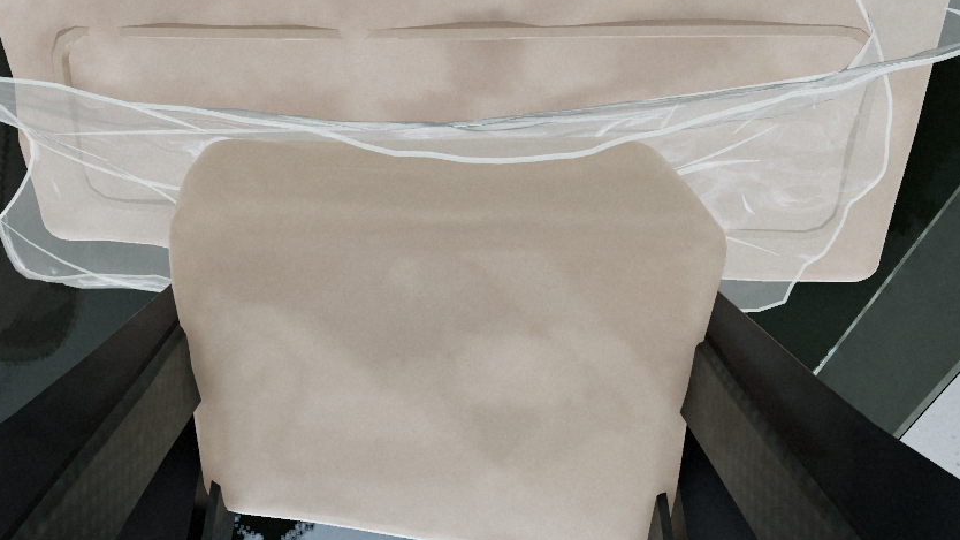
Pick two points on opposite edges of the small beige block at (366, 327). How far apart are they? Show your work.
Actual span ≈ 4.9 cm
Opposite edges: (177, 309), (692, 358)
Span in pixels = √((692 − 177)² + (358 − 309)²) = 517 px
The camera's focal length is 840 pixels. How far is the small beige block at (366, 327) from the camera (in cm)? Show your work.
Depth = focal length × actual span / span in pixels = 840 × 4.9 / 517 = 8.0 cm
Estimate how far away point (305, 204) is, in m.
0.07
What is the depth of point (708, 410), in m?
0.08
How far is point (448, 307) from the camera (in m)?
0.08
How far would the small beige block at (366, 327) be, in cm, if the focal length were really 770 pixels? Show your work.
Depth = focal length × actual span / span in pixels = 770 × 4.9 / 517 = 7.3 cm
